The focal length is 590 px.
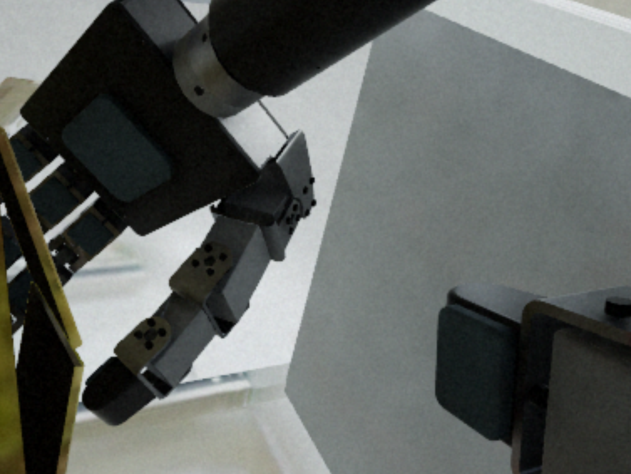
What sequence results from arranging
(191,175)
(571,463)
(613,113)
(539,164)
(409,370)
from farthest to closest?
(409,370)
(539,164)
(613,113)
(191,175)
(571,463)

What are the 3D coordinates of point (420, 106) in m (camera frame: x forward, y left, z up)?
(0.461, -0.079, 0.099)

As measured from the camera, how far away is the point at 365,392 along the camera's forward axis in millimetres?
558

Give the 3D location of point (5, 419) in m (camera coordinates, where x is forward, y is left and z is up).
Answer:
(0.152, 0.084, -0.049)

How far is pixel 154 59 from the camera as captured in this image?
0.26m

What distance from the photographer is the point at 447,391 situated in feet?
0.39

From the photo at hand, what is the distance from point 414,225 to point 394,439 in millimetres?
194

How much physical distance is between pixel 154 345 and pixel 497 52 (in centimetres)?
28.5

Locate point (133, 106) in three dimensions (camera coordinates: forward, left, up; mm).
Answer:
(282, 89, 64)

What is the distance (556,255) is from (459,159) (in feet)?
0.33

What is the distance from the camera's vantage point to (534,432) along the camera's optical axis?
0.11 m

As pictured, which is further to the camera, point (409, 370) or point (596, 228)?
point (409, 370)

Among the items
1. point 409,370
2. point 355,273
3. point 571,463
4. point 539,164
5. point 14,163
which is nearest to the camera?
point 571,463

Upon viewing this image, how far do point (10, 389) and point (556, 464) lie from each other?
0.13 m

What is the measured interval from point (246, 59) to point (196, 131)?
0.200ft

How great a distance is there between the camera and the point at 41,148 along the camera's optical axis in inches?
14.04

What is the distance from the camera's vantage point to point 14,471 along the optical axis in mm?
153

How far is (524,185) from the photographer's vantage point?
382mm

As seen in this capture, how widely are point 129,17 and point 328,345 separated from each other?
0.43 m

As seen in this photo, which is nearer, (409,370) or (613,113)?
(613,113)

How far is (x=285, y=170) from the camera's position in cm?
29.6

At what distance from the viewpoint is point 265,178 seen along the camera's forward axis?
0.33 m

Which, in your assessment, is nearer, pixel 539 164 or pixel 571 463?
pixel 571 463
